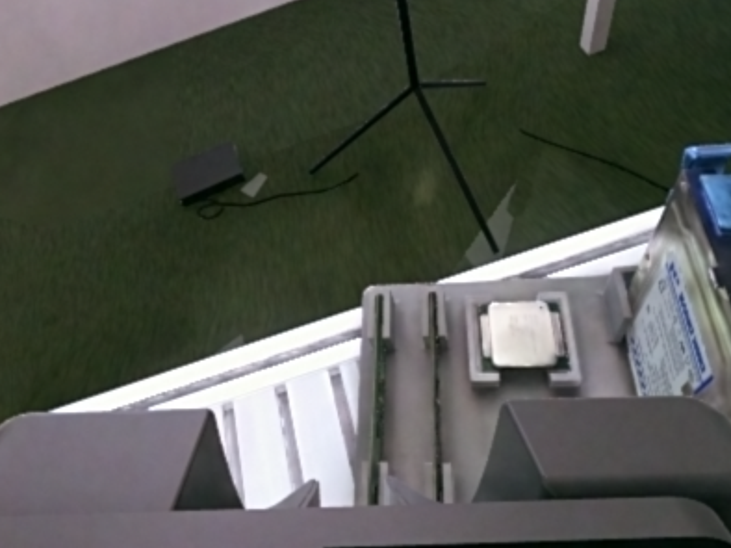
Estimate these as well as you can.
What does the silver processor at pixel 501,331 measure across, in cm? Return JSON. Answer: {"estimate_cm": 5.2}
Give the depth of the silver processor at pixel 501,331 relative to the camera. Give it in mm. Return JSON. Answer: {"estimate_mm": 347}
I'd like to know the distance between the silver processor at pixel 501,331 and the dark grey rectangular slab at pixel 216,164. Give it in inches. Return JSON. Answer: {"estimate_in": 55.5}
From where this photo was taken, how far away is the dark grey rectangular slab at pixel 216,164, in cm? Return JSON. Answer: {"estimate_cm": 164.3}
